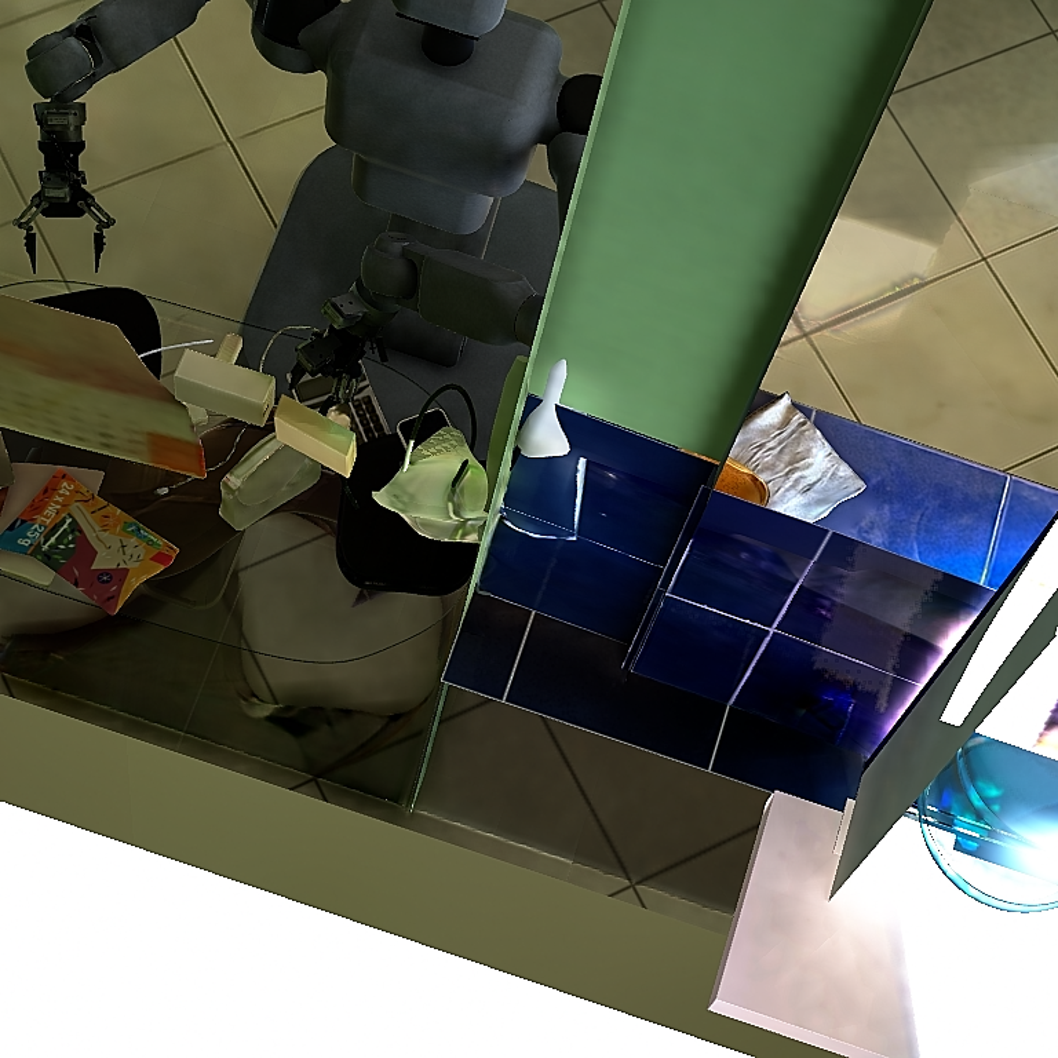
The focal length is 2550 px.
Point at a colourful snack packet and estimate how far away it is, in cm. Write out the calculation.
Position in the image: (119, 543)
Edge pixels: (27, 506), (138, 582)
Apparent size = √((138 - 27)² + (582 - 506)²) = 135 px
Real size ≈ 21.3 cm
Distance from the camera = focal length × real size / apparent size = 2550 × 21.3 / 135 = 402.3 cm
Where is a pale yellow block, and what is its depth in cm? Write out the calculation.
Position in the image: (292, 419)
Edge pixels: (278, 403), (355, 445)
Apparent size = √((355 - 278)² + (445 - 403)²) = 88 px
Real size ≈ 10.9 cm
Distance from the camera = focal length × real size / apparent size = 2550 × 10.9 / 88 = 315.9 cm
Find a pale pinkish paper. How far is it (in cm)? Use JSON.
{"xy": [36, 477], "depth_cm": 403.4}
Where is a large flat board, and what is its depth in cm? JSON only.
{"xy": [117, 400], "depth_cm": 331.6}
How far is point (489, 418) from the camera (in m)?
4.37
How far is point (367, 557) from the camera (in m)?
3.97
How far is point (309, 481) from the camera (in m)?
4.06
